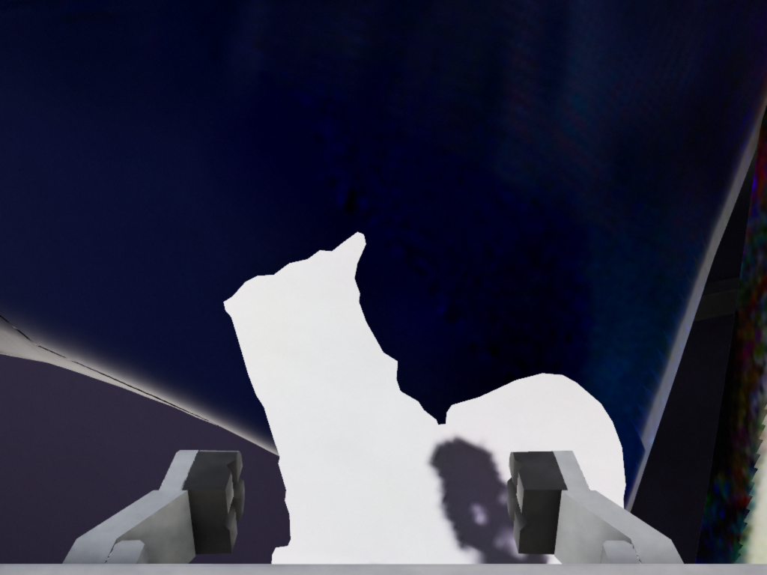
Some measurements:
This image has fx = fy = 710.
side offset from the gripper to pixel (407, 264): 1.4 centimetres right
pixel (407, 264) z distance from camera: 33.9 centimetres
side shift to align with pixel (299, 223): 3.8 centimetres left
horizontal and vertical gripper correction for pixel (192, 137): 8.7 centimetres left, 4.8 centimetres up
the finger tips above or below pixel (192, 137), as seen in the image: below
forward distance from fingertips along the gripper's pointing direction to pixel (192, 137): 18.9 centimetres
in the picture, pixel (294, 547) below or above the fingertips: below
